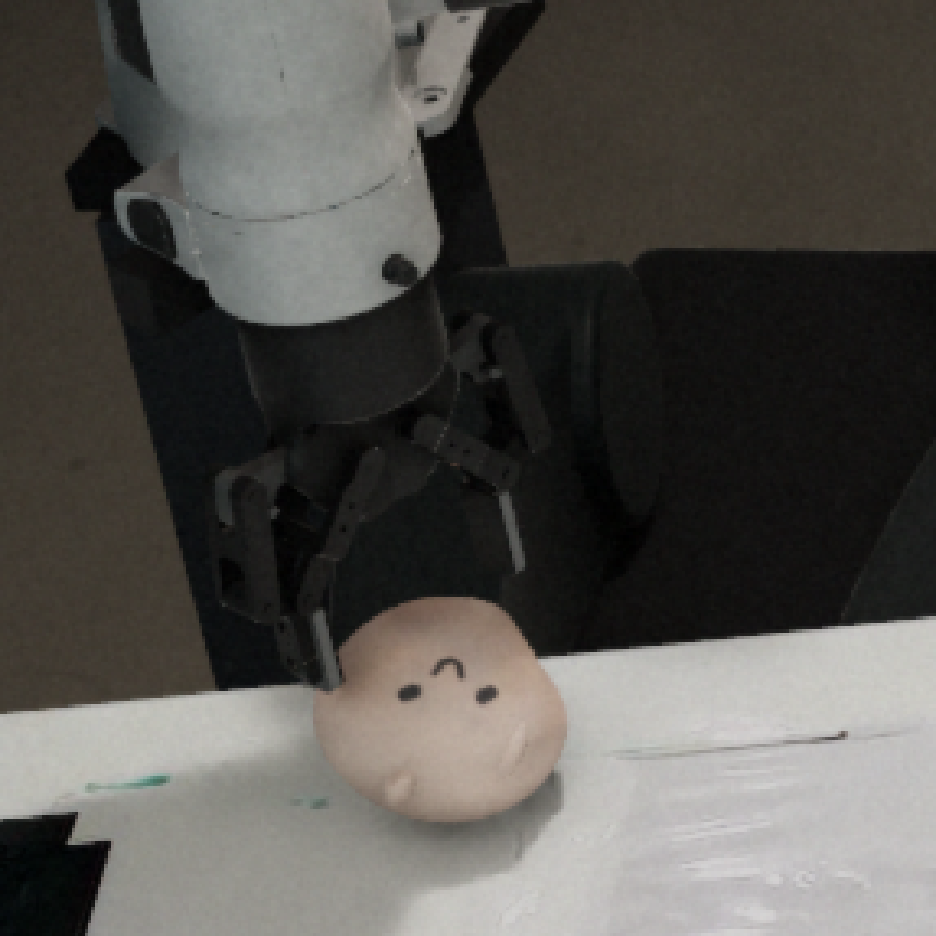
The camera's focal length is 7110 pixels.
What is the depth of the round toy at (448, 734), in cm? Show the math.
True size ≈ 8.9 cm
Edges: (373, 620), (500, 811)
Size in the image = √((500 − 373)² + (811 − 620)²) = 229 px
Distance = focal length × true size ÷ size in the image = 7110 × 8.9 ÷ 229 = 276.3 cm
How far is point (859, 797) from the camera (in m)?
2.697
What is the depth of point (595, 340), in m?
3.398
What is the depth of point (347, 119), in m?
2.556
